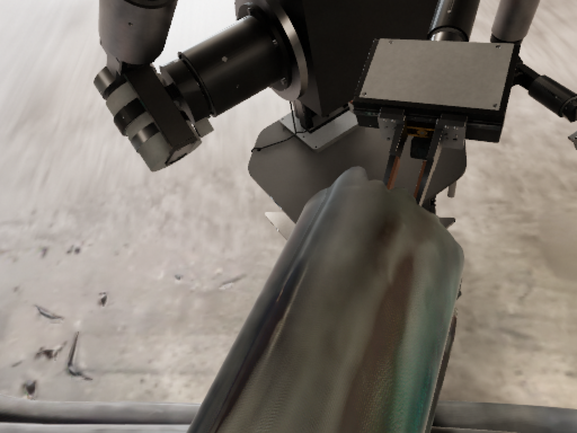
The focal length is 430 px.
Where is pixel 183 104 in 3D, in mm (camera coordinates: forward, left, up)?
(706, 174, 185)

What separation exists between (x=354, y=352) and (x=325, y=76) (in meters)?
0.599

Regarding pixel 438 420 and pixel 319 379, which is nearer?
pixel 319 379

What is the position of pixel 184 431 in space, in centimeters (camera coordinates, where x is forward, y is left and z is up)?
(93.8, 22.9, -47.1)

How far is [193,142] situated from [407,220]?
432mm

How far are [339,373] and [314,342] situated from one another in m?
0.023

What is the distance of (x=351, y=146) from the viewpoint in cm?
117.4

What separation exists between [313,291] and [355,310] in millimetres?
30

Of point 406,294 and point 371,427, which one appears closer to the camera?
point 371,427

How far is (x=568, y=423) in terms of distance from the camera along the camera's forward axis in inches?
34.58

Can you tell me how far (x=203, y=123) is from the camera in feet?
2.340

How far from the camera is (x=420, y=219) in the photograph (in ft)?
1.046

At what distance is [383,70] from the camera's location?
1.434 ft

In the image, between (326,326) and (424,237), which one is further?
(424,237)

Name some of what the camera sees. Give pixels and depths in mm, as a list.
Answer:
- dark scrap strips [71,368]: 1287 mm

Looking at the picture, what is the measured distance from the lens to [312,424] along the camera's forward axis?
0.236 metres

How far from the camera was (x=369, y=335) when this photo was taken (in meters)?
0.267

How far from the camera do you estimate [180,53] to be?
689 mm
